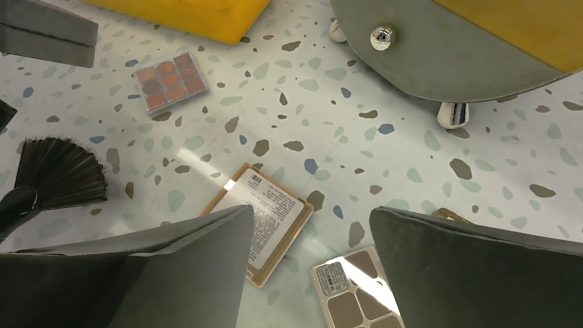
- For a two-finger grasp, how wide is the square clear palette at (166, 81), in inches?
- approximately 2.6 inches
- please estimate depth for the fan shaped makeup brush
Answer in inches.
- approximately 7.0 inches
